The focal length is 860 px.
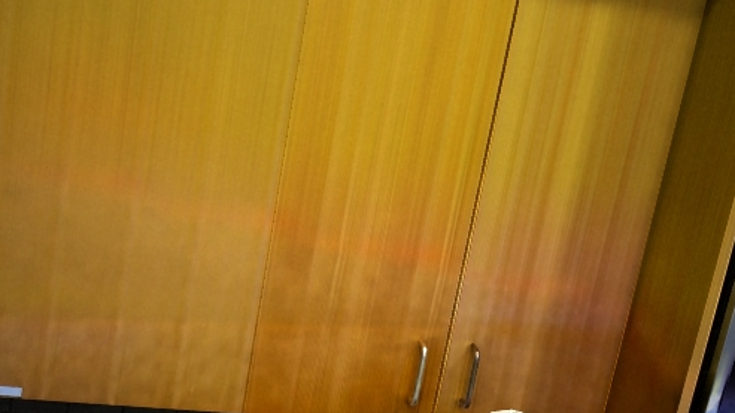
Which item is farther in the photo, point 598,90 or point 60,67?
point 598,90

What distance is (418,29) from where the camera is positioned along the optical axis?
123.9 centimetres

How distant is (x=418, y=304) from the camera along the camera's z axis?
4.408ft

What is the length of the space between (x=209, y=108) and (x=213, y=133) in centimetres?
3.6

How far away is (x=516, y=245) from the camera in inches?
53.36

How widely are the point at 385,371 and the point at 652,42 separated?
2.149 ft

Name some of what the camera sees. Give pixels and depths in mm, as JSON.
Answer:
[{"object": "cabinet door", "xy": [364, 157], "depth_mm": 1269}]

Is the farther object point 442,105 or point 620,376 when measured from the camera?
point 620,376

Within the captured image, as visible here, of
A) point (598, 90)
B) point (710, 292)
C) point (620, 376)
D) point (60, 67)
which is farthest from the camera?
point (620, 376)

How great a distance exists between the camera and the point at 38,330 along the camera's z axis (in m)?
1.237

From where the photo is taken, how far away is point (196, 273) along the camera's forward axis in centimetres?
126.3

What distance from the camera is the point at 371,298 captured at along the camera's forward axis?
1326 millimetres

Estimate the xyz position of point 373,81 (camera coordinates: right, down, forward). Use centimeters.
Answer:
(0.9, -18.1, 124.4)

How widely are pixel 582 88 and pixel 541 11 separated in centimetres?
13.6

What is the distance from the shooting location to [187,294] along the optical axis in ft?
4.160

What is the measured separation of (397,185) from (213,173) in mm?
271

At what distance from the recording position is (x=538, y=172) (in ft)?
4.373

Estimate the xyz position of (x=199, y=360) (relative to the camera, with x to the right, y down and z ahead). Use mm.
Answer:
(-253, 231, 1296)
